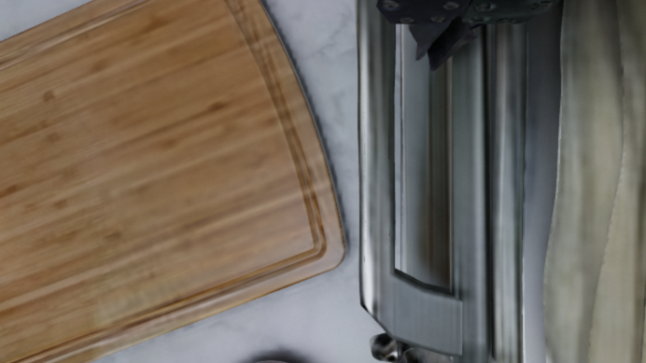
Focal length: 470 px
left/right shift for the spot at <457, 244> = Right by 0.7 in
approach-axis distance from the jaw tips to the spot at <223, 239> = 8.6 in
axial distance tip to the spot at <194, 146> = 8.8 in
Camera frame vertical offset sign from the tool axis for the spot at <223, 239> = Down
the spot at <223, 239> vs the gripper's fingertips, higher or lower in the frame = Lower
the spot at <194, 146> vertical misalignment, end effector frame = Down by 1.0 in
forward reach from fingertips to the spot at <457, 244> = 0.5 in
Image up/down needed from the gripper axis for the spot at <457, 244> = Down
